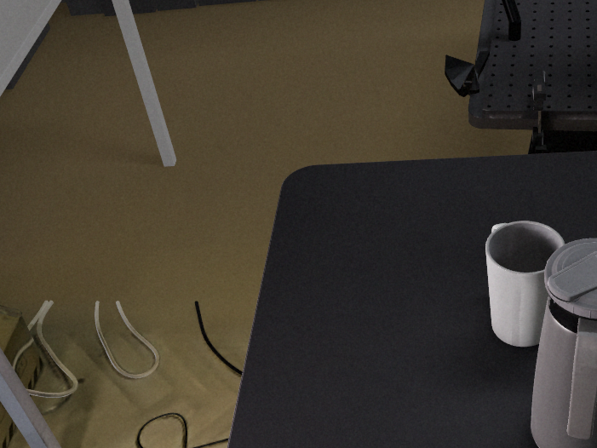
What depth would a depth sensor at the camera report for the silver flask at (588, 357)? 69.6 cm.
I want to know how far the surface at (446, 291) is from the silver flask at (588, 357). approx 36.1 cm
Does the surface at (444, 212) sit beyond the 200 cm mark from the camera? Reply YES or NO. NO
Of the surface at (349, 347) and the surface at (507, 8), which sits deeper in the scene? The surface at (507, 8), it's more distant.
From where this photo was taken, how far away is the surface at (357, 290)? 107.7 cm or so.
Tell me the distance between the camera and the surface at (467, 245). Close to 110.8 cm.
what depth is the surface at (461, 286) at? Approximately 105.4 cm.
